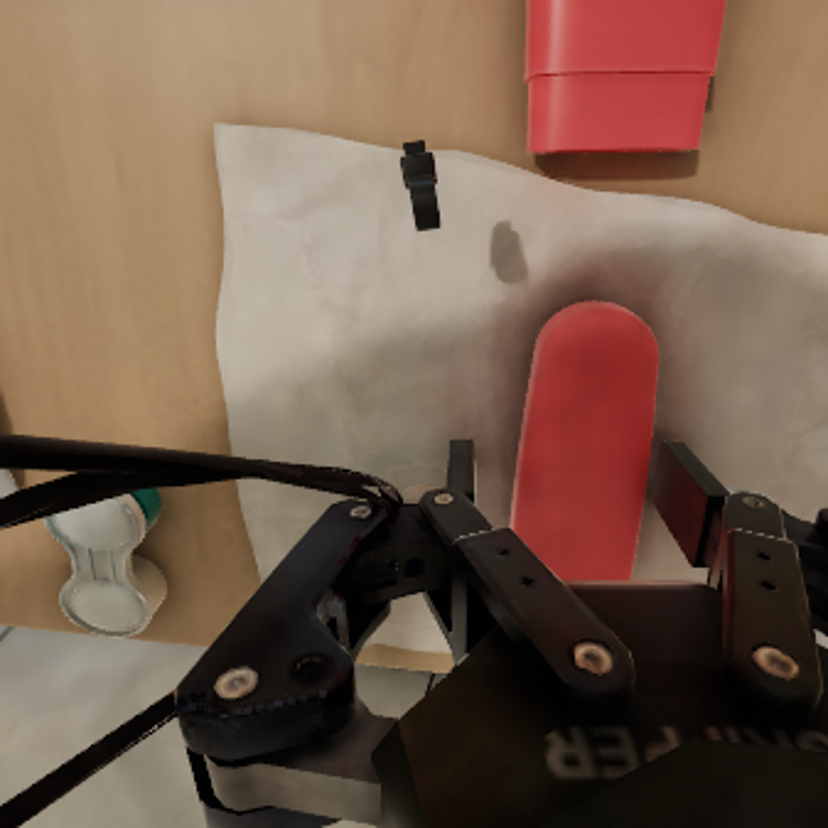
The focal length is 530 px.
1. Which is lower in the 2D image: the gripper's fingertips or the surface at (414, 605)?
the surface at (414, 605)
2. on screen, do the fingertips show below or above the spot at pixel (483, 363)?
below
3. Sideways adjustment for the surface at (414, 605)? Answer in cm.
left: 5.2 cm
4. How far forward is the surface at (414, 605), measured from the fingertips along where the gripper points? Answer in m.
roughly 0.007 m
